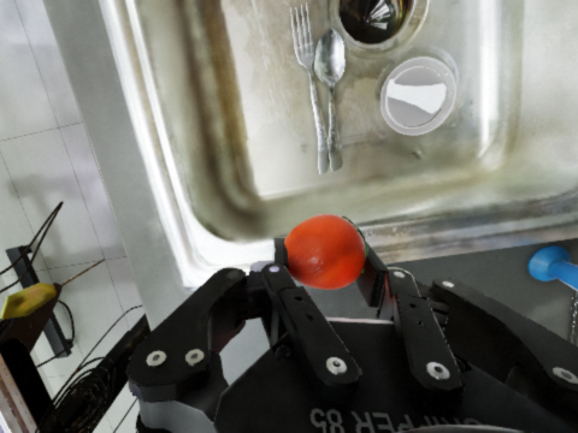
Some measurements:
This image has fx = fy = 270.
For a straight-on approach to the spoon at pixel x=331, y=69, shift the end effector 1.7 inches to the right and 5.7 inches up.
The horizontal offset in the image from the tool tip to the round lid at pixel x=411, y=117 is 5.7 inches to the right.
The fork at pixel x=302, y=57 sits 10.8 inches from the gripper's fingertips.
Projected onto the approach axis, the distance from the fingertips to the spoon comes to 8.8 inches.
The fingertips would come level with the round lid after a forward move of 8.3 inches.
